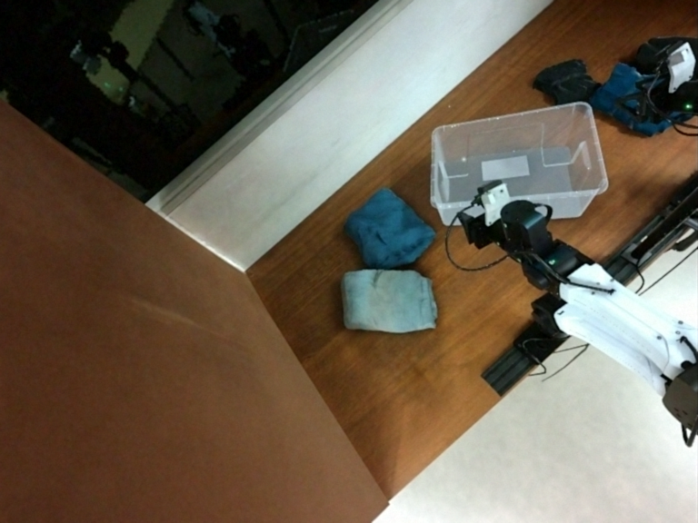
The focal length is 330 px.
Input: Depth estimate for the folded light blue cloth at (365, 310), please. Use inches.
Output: 35.1
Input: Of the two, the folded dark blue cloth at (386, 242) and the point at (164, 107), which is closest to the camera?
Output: point at (164, 107)
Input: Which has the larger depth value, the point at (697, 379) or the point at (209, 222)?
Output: point at (209, 222)
